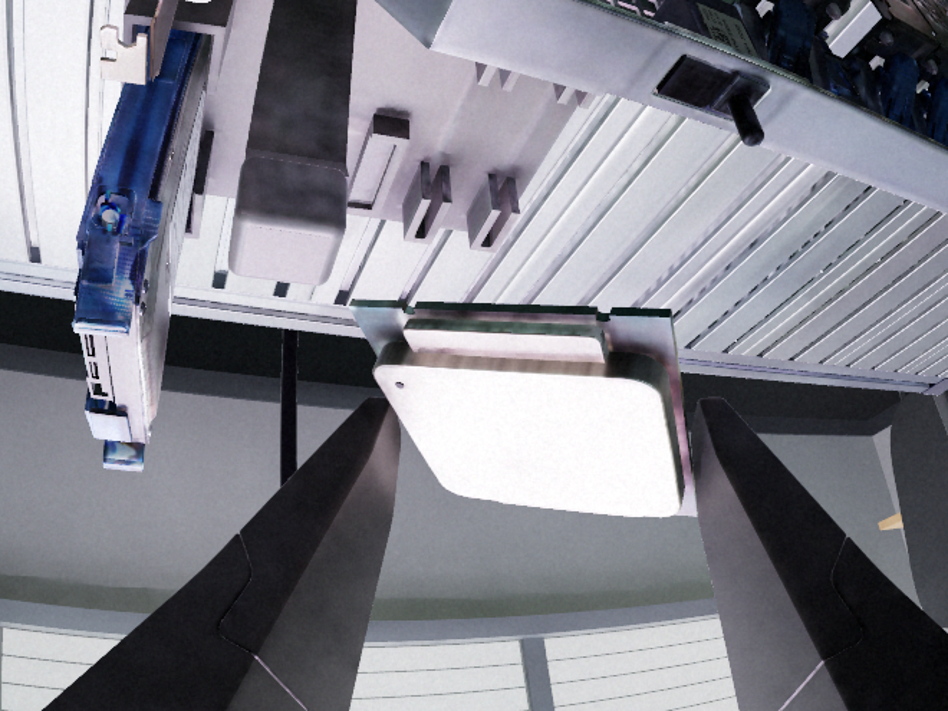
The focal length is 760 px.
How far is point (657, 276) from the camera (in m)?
0.508
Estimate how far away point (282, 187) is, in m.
0.184
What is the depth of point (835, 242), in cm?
50.4
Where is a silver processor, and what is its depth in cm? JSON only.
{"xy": [581, 443], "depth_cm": 10.8}
